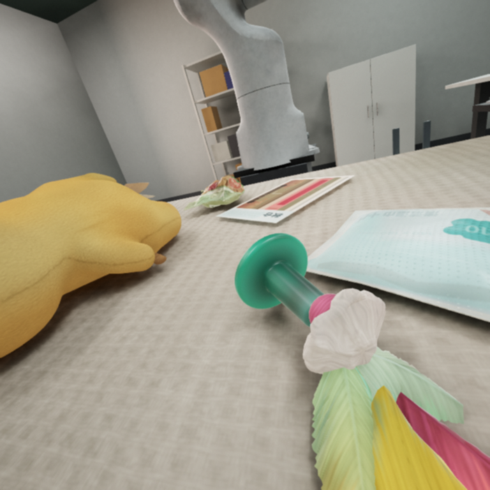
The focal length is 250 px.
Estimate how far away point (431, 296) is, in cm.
9.4
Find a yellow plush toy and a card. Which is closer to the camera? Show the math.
Yellow plush toy: pixel (46, 255), depth ≈ 14.2 cm
Card: pixel (273, 211), depth ≈ 24.5 cm
Comparison: 14.2 < 24.5
Closer: yellow plush toy
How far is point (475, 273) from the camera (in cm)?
9.1
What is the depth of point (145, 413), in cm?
8.9
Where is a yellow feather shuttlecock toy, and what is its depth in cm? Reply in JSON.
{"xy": [385, 394], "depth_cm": 6.3}
